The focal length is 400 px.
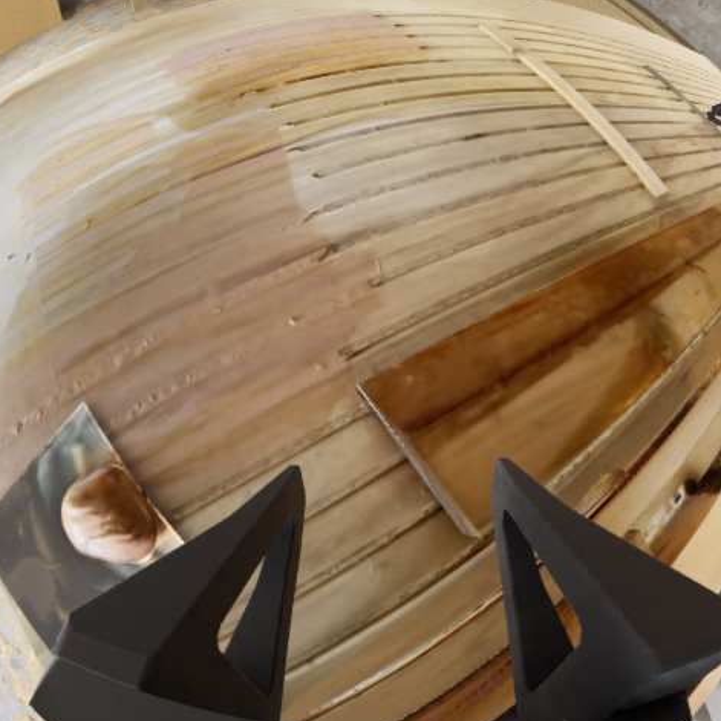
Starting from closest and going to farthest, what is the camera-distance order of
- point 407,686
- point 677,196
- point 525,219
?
point 407,686
point 525,219
point 677,196

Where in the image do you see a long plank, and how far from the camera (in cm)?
(579,340), 20.4 cm

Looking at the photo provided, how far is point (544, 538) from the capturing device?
6.6 centimetres

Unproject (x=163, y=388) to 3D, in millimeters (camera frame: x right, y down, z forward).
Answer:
(-101, 13, 190)

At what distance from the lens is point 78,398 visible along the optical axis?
181mm

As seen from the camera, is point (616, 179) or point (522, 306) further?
point (616, 179)

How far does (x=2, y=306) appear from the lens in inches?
7.48

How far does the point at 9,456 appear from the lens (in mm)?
163

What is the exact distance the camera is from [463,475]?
17.1cm

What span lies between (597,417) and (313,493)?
6.03 inches

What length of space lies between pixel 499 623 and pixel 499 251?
0.732 ft

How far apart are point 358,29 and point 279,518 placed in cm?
46.5

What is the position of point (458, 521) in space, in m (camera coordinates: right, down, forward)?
(0.046, 0.077, 0.178)

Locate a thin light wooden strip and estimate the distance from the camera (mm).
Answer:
(616,137), 323 mm

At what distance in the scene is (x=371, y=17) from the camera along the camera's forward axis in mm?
351

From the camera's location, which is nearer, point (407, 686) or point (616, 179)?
point (407, 686)

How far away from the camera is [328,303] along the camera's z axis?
0.22m

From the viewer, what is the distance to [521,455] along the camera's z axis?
177mm

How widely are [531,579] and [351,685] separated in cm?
13.3
